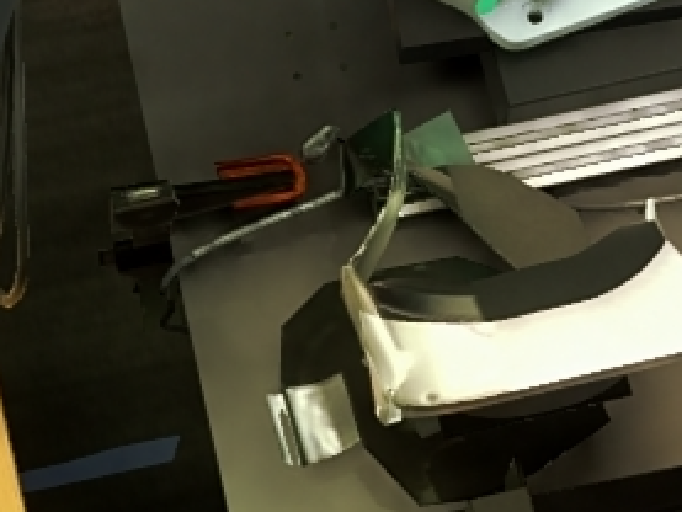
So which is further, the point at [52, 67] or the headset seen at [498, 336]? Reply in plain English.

The point at [52, 67] is the more distant one.

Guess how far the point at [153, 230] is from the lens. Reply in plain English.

Approximately 1.46 meters.

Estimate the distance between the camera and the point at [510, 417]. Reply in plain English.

Somewhere near 1.31 meters.

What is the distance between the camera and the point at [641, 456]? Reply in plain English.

Somewhere near 1.42 meters.

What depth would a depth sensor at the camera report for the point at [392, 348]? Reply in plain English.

I'd estimate 1.27 meters.

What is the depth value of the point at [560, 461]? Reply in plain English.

About 1.42 meters from the camera.

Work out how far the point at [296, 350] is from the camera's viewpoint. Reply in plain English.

The depth is 1.42 meters.

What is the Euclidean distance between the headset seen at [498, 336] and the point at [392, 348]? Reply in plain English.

Close to 0.05 meters.

